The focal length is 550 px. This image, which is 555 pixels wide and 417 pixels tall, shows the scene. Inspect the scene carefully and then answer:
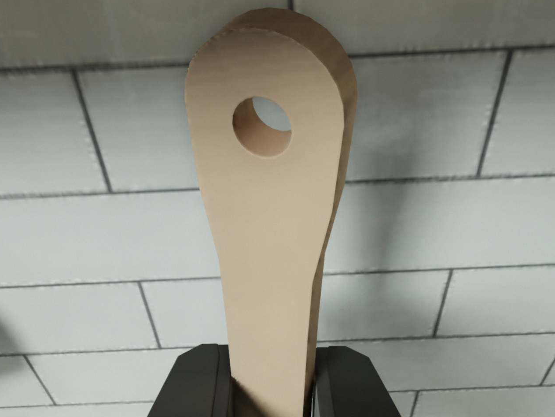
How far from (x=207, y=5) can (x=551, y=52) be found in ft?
0.25

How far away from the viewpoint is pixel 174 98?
130 mm

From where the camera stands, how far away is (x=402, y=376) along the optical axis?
0.22 metres

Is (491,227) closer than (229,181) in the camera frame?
No

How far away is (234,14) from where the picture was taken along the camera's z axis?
0.12 meters

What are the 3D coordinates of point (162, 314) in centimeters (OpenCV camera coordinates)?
(-3.9, 3.6, 18.5)

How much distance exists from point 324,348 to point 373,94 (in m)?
0.06

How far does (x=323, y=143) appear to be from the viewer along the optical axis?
71mm

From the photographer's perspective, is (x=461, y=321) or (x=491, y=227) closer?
(x=491, y=227)

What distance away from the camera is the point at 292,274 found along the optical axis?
0.09 meters

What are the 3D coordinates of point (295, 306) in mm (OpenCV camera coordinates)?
(3, 16, 92)

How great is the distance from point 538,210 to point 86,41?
12.7 cm

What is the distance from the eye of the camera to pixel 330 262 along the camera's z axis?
0.17 meters

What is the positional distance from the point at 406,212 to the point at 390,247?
0.047ft

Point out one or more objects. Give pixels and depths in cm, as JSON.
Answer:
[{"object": "wooden spoon", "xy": [247, 207], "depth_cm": 8.2}]

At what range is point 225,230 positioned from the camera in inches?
3.40

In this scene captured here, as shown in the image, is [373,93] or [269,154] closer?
[269,154]

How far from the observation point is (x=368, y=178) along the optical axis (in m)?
0.15
